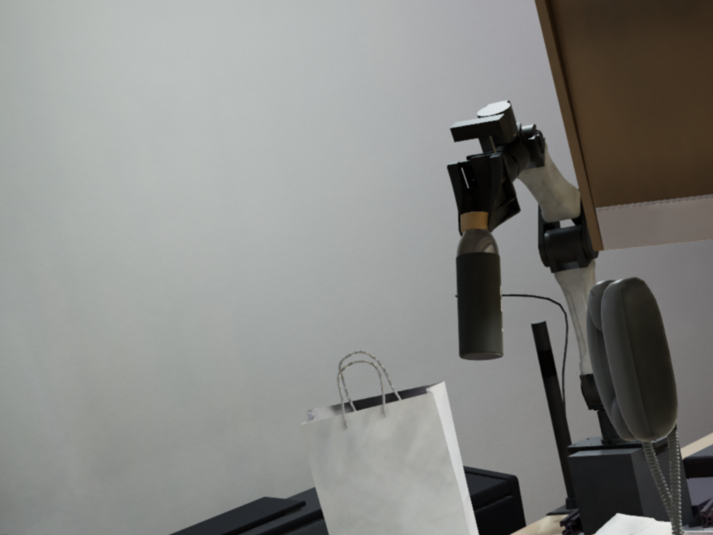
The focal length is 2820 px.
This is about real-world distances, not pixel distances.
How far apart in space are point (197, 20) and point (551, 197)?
1.523 meters

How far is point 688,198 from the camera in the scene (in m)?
3.714

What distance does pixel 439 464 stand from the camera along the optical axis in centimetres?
452.0

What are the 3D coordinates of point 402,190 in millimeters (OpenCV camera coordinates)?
(106, -176, 6477)

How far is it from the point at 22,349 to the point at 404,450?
1.402 m

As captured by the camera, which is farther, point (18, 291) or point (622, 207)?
point (18, 291)

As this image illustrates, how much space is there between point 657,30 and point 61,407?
237.6 cm

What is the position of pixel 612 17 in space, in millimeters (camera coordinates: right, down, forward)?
(339, -331, 3733)

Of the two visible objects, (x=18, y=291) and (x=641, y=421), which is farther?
(x=18, y=291)

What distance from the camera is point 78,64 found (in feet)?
19.203

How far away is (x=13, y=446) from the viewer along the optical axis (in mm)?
5668

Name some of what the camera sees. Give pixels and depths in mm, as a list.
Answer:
- white bag [397, 445]: 4526 mm
- black bottle [487, 317]: 4439 mm

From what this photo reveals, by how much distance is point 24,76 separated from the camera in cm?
575.4

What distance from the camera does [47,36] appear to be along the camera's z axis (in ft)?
19.037

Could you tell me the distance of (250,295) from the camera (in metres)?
6.133

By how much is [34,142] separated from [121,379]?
1.730ft

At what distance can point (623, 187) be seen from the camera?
12.428 ft

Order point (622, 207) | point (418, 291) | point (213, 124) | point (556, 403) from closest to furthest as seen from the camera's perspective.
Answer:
1. point (622, 207)
2. point (556, 403)
3. point (213, 124)
4. point (418, 291)
